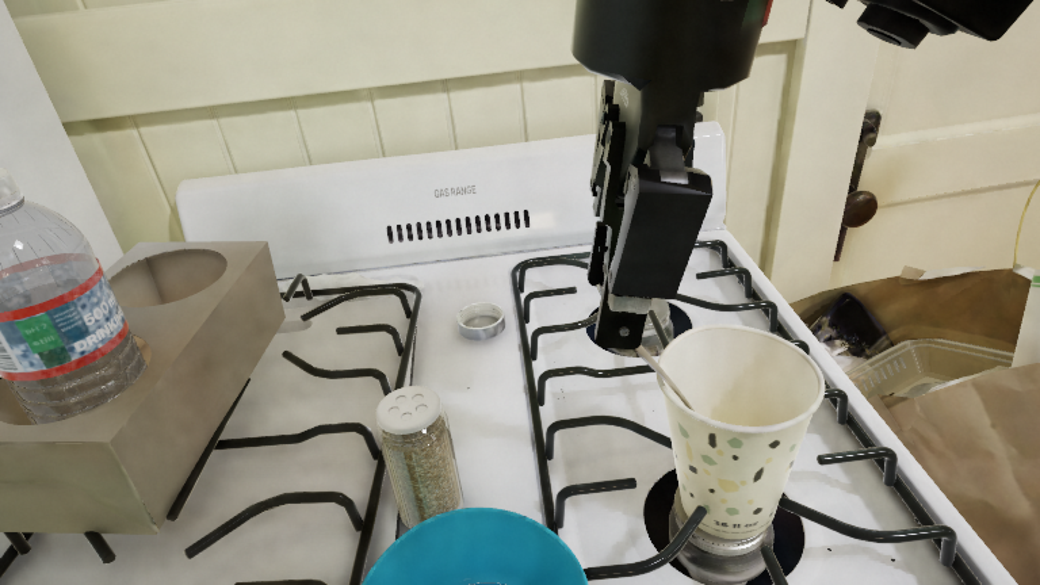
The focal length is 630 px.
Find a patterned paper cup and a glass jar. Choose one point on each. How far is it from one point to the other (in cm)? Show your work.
Patterned paper cup: at (719, 447), depth ≈ 34.0 cm
Glass jar: at (415, 461), depth ≈ 37.0 cm
Difference across the image ≈ 16.9 cm
Depth difference = 37.0 - 34.0 = 3.0 cm
Total distance = √(difference across the image² + depth difference²) = √(16.9² + 3.0²) = 17.2 cm
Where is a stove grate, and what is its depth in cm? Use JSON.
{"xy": [570, 490], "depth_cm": 39.1}
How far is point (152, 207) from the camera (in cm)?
72.7
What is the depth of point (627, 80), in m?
0.238
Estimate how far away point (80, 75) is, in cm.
62.6
